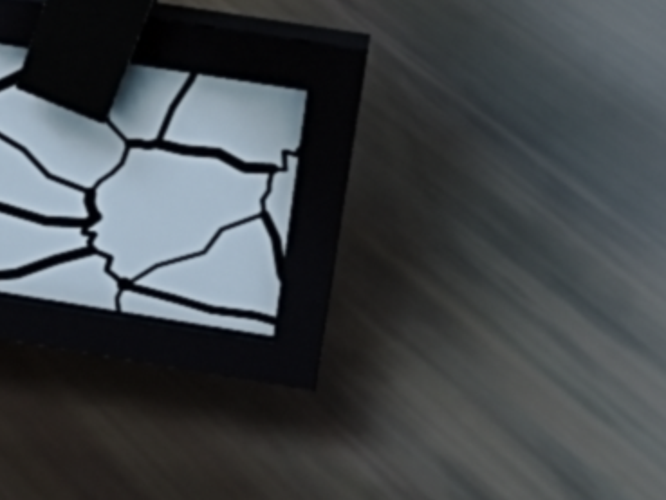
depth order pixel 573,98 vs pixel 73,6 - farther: Pixel 573,98
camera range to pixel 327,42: 0.422 m
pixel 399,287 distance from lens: 0.544 m
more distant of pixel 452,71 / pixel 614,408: Pixel 452,71
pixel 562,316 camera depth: 0.544 m
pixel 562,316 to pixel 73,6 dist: 0.215 m
